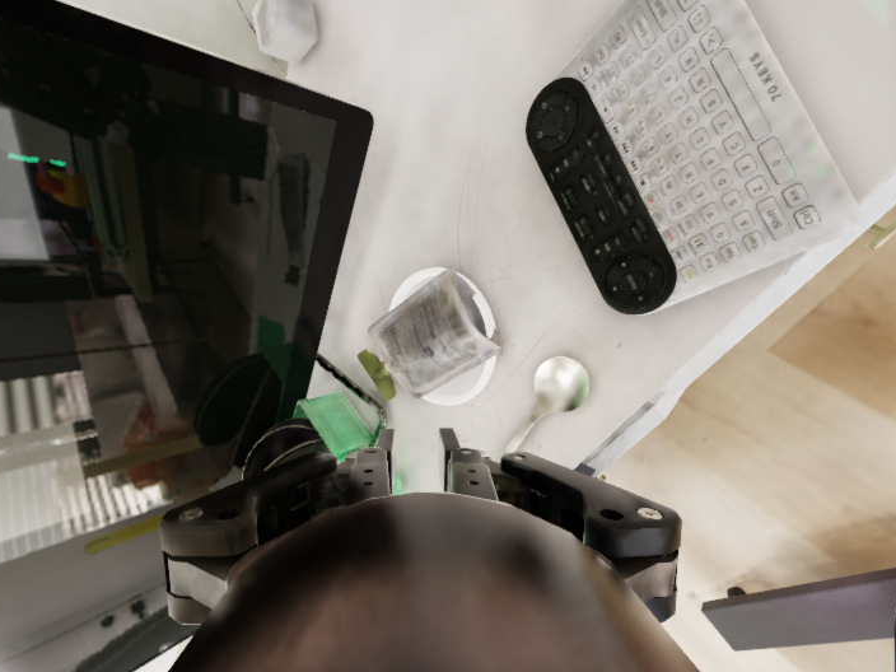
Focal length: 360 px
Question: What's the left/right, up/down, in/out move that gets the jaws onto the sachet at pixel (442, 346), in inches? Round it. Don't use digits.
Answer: right: one inch, up: two inches, forward: four inches

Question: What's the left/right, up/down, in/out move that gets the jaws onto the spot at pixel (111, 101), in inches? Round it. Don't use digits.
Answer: left: six inches, up: seven inches, forward: one inch

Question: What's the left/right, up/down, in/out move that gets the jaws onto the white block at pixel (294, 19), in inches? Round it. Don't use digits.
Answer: left: four inches, up: thirteen inches, forward: seven inches

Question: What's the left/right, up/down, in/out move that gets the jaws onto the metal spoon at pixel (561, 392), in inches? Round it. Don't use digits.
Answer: right: four inches, up: one inch, forward: three inches

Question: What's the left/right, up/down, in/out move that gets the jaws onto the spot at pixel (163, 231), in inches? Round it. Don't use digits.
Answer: left: six inches, up: five inches, forward: two inches

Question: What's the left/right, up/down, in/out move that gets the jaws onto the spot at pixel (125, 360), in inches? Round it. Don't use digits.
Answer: left: nine inches, up: one inch, forward: four inches

